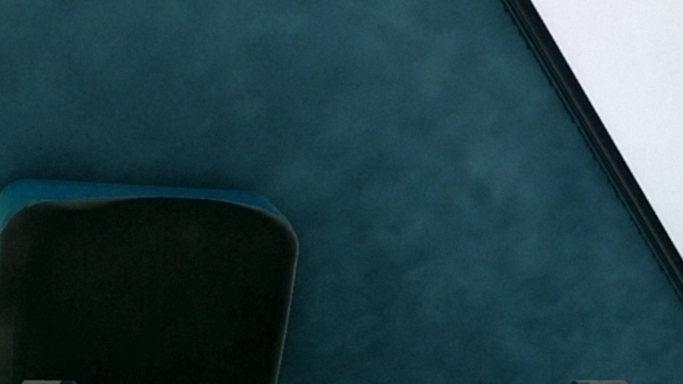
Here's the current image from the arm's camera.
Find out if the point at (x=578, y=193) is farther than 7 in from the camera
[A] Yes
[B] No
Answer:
A
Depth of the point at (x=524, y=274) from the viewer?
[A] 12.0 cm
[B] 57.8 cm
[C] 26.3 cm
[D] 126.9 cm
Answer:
C
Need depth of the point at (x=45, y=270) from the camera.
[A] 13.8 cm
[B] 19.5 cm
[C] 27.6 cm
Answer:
B
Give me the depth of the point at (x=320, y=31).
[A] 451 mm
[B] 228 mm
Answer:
B
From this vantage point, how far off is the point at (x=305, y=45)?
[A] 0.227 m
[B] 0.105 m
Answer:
A
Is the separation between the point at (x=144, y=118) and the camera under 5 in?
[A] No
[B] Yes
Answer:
A
